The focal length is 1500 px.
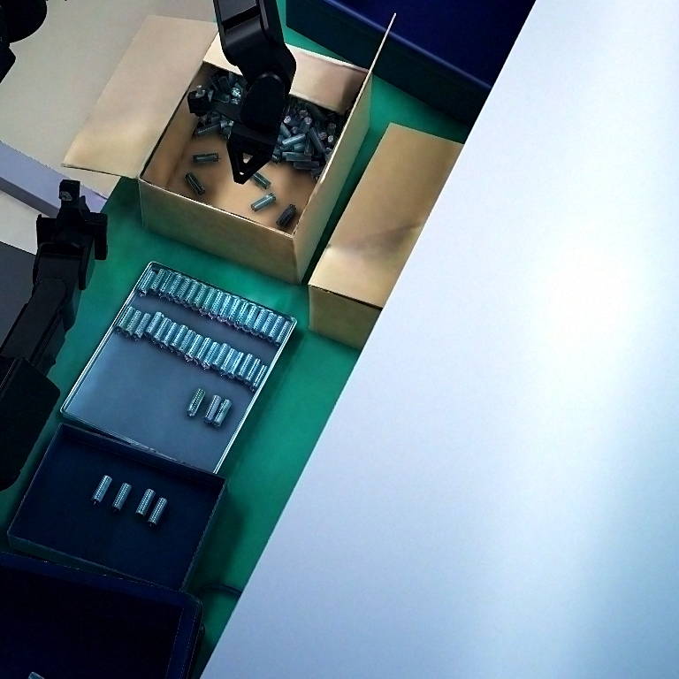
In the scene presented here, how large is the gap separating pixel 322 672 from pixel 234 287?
3.493 ft

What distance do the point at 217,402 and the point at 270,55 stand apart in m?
0.502

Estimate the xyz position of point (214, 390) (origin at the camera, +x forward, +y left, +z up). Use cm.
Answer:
(219.7, 18.4, -7.5)

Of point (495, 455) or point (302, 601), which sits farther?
point (495, 455)

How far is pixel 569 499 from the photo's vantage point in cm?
140.6

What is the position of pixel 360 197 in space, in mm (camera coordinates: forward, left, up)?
(2244, -31, 213)

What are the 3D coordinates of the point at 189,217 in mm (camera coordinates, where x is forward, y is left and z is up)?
(2258, 226, 185)

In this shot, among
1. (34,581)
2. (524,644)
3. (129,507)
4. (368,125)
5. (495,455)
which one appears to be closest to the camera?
(524,644)

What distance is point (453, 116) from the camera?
248.6 cm

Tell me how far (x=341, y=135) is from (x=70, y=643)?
794 mm

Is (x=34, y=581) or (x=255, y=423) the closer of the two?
(x=34, y=581)

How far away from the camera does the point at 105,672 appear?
1.954m

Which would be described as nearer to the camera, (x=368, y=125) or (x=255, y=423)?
(x=255, y=423)

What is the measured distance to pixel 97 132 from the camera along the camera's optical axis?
230.2 cm

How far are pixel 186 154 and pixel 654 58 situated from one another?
3.064 ft

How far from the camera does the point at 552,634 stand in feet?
4.387

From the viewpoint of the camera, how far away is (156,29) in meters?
2.414

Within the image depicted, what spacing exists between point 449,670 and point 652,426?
32.3cm

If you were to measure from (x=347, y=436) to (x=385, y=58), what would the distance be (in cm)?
119.2

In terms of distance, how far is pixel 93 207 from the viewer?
315.6 centimetres

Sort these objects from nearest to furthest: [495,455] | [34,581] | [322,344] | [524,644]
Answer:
[524,644] → [495,455] → [34,581] → [322,344]

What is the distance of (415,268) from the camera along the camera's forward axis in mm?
1526

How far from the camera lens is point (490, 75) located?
2.538 m
